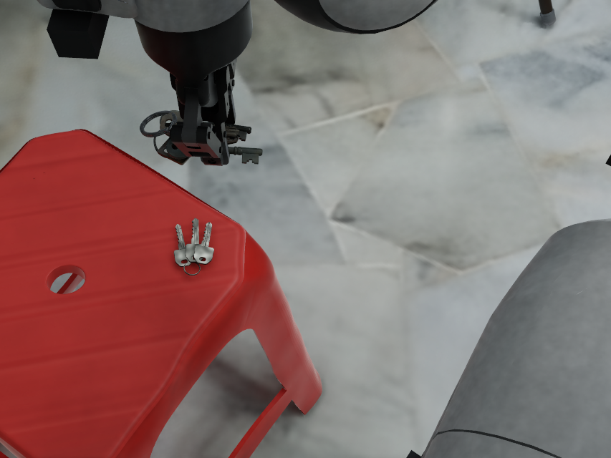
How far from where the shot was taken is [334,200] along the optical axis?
1300 mm

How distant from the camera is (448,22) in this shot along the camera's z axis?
4.804ft

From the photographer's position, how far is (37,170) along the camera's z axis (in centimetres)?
80.8

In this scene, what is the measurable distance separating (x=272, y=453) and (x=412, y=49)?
0.735m

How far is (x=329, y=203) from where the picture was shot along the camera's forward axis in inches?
51.07

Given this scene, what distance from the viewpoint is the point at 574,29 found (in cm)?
145.3

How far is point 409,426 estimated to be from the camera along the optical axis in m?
1.133

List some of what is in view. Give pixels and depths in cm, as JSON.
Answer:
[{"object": "red plastic stool", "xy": [136, 357], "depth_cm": 71.7}, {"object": "small keys", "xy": [202, 250], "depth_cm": 76.0}]

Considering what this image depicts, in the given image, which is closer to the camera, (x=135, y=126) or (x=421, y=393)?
(x=421, y=393)

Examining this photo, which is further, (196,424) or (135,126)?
(135,126)

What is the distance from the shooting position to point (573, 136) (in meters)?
1.349

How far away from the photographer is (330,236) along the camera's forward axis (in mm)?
1270

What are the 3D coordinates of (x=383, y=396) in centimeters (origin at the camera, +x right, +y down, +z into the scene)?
(10.9, 23.5, 115.3)

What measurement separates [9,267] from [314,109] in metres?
0.725

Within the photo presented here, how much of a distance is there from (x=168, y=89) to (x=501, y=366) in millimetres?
1164

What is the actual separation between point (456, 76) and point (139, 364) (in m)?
0.888

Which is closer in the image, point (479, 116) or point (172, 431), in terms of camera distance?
point (172, 431)

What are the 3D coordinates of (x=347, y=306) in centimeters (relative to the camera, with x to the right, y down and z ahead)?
(6.1, 11.5, 121.6)
